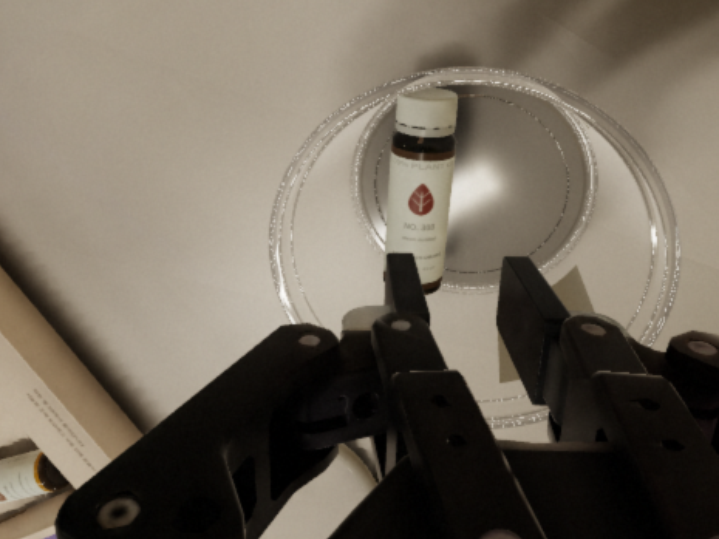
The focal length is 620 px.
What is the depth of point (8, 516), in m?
0.393
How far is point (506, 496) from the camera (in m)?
0.076
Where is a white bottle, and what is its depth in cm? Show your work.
Position in the image: (424, 193)
Endpoints: (388, 205), (449, 209)
Span in pixels = sqrt((449 - 388)^2 + (209 - 205)^2) = 61 px
Actual span ≈ 2.3 cm
Distance = focal length * actual span / span in pixels = 620 * 2.3 / 61 = 23.4 cm
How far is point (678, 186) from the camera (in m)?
0.229
